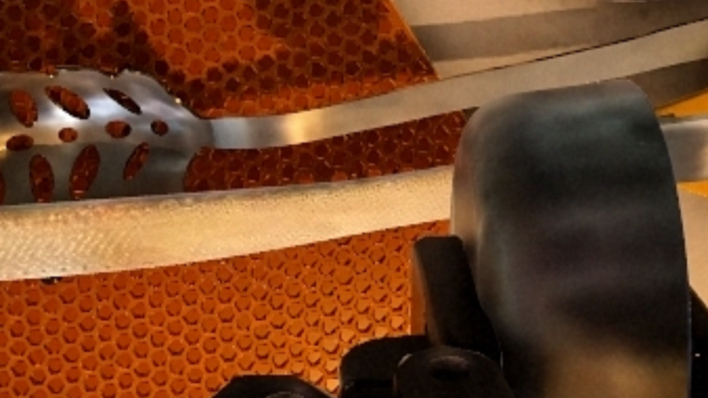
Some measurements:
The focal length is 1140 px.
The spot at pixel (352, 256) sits 13 inches from the camera.
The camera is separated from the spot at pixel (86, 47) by 13 inches.
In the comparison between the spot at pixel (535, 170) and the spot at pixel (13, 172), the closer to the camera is the spot at pixel (535, 170).
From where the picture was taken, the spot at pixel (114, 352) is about 13 inches away.
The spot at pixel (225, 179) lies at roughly 13 inches from the camera.
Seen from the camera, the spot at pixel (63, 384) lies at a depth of 13 inches.
